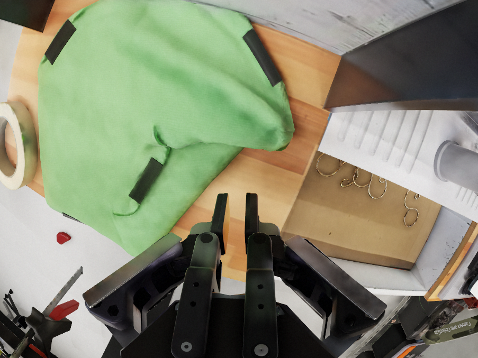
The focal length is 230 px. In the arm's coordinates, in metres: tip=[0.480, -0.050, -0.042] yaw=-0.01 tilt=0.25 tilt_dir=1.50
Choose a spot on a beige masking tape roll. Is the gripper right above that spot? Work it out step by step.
Beige masking tape roll: pixel (28, 146)
Going straight down, the gripper lands at: (240, 183)
Error right in the image ≈ -0.246 m
Error up in the image ≈ 0.044 m
Image right, in the arm's axes = (cos(yaw), sin(yaw)) = (cos(-0.01), sin(-0.01)) = (1.000, -0.010)
Image up, in the arm's axes = (-sin(yaw), cos(yaw)) = (0.010, 1.000)
Move = error right × image right + error up × image up = -0.246 × (1.000, -0.010) + 0.044 × (0.010, 1.000) = (-0.246, 0.046) m
New position = tip + move = (0.480, -0.050) + (-0.246, 0.046) = (0.234, -0.004) m
Length of the move = √((-0.246)² + 0.046²) = 0.250 m
Lined up (within 0.02 m)? 0.250 ≥ 0.02, so no
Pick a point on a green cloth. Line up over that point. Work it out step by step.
Green cloth: pixel (169, 100)
Going straight down, the gripper lands at: (240, 183)
Error right in the image ≈ -0.050 m
Error up in the image ≈ 0.074 m
Image right, in the arm's axes = (cos(yaw), sin(yaw)) = (cos(-0.01), sin(-0.01)) = (1.000, -0.010)
Image up, in the arm's axes = (-sin(yaw), cos(yaw)) = (0.010, 1.000)
Move = error right × image right + error up × image up = -0.050 × (1.000, -0.010) + 0.074 × (0.010, 1.000) = (-0.049, 0.074) m
New position = tip + move = (0.480, -0.050) + (-0.049, 0.074) = (0.431, 0.024) m
Length of the move = √((-0.049)² + 0.074²) = 0.089 m
Already lined up (within 0.02 m)? 0.089 ≥ 0.02, so no
